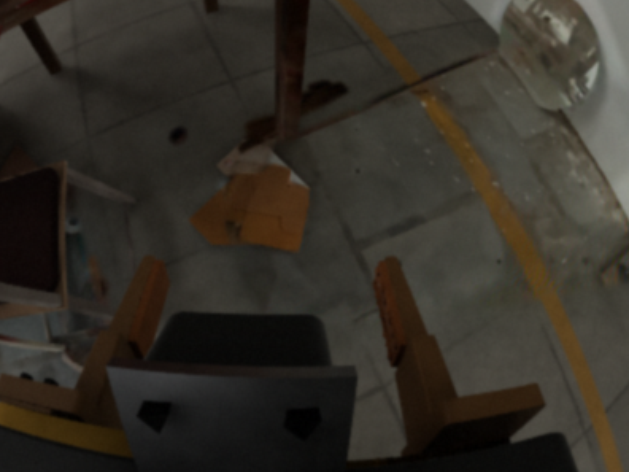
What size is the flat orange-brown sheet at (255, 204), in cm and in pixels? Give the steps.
Actual span ~ 30.0 cm
Edge pixels: (208, 201), (306, 209)
Apparent span = sqrt((306 - 208)**2 + (209 - 201)**2) = 98 px
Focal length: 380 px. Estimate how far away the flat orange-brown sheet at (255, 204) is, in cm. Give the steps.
Distance from the camera = focal length * actual span / apparent span = 380 * 30.0 / 98 = 116.3 cm
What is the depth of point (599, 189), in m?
1.216
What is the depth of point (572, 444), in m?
0.860
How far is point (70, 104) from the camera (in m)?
1.293
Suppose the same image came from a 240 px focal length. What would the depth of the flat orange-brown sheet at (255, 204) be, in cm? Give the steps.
Distance from the camera = focal length * actual span / apparent span = 240 * 30.0 / 98 = 73.5 cm
